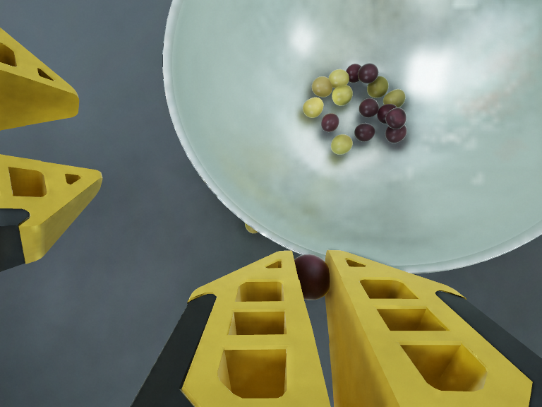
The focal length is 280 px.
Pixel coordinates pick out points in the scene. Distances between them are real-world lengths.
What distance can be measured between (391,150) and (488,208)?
8.0 cm

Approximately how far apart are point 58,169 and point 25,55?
0.055m

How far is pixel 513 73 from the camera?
0.169 metres

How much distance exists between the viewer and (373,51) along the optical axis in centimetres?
21.5

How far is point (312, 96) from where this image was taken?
0.733ft

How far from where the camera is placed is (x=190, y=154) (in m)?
0.129

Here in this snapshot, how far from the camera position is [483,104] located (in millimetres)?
181

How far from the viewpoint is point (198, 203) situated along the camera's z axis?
0.734ft

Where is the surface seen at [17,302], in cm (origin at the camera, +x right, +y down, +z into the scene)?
(-20.3, 7.9, 22.8)

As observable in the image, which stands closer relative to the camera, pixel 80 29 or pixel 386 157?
pixel 386 157

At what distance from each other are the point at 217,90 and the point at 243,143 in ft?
0.119

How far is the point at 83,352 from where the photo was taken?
218mm

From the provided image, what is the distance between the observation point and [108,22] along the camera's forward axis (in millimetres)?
252

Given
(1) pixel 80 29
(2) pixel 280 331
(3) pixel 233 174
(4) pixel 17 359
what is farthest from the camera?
(1) pixel 80 29

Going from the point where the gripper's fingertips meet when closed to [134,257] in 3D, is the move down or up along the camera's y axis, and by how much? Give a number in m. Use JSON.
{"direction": "down", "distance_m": 0.024}

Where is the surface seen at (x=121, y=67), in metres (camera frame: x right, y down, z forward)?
(-0.130, -0.117, 0.246)

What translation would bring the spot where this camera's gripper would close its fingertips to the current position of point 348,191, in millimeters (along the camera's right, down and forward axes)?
(42, -27, 106)

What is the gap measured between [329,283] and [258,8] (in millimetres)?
185

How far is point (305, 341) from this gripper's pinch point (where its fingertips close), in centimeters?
4.7

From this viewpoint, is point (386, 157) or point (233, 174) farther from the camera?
point (386, 157)

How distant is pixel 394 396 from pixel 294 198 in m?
0.150

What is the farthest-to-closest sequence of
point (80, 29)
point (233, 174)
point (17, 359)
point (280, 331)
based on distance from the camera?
point (80, 29)
point (17, 359)
point (233, 174)
point (280, 331)

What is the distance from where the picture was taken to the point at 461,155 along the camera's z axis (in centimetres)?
18.2

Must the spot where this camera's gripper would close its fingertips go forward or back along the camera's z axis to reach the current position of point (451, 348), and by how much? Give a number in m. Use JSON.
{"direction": "back", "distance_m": 0.046}

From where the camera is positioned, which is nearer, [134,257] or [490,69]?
[490,69]

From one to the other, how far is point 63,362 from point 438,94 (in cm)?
34.2

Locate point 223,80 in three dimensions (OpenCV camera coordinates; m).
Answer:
(-0.031, -0.079, 0.184)
